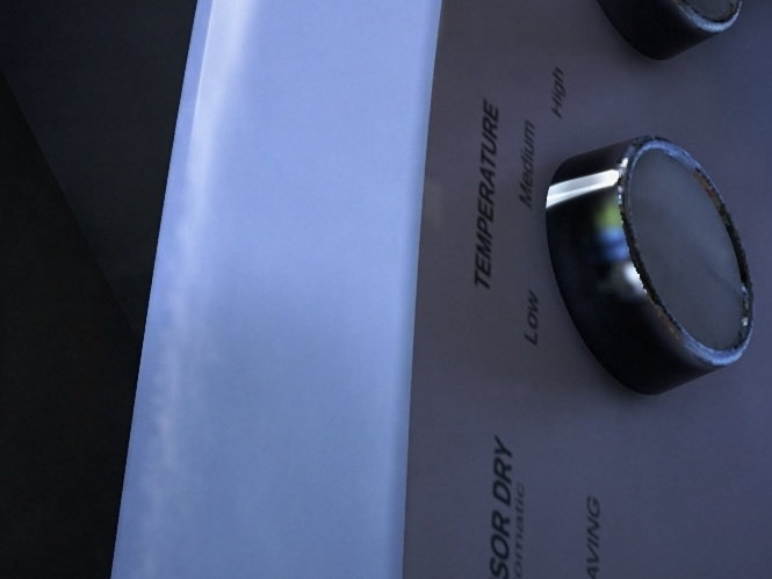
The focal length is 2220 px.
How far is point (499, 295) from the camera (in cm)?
41.4
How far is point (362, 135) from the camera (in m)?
0.412
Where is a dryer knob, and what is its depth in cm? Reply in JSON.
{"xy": [658, 236], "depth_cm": 43.6}
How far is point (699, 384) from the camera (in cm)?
46.8
